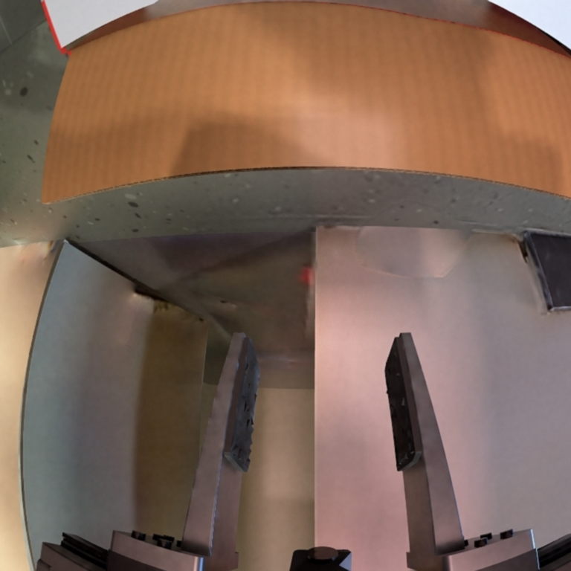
In the pointing direction, the distance still to close between the jaws and pixel (155, 47) is 9cm.
The gripper's remaining advance to be level with pixel (462, 427) is 6cm.
Depth-wise, along the approach, pixel (78, 105) lies in front of the fingers by 8cm.
To line the gripper up with pixel (78, 105), it needs to move 13cm left.
The sideways correction needed to align the end effector with pixel (462, 427) is 19cm right.
To be in line with pixel (155, 47), the fingertips should slide 8cm left.
